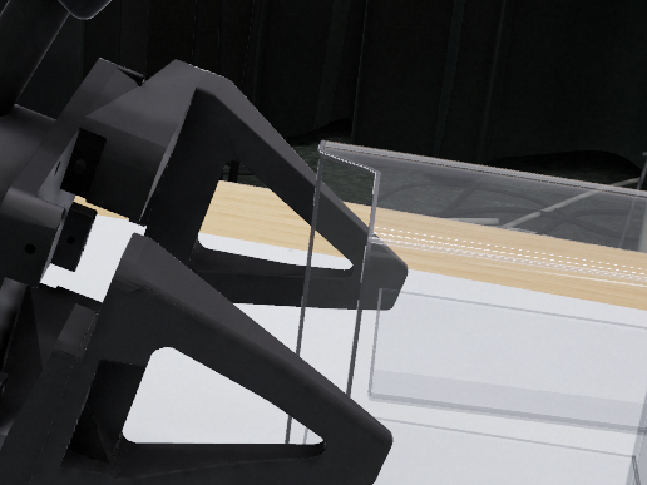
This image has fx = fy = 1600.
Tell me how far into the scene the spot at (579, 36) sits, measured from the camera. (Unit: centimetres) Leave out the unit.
235
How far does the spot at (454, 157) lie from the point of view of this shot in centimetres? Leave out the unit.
236
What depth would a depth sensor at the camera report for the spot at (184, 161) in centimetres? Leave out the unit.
45
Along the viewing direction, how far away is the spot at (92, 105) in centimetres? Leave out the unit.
41
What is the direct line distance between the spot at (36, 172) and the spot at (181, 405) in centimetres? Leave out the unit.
19
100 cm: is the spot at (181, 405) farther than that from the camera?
No.
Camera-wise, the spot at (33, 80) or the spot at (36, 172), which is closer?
spot at (36, 172)
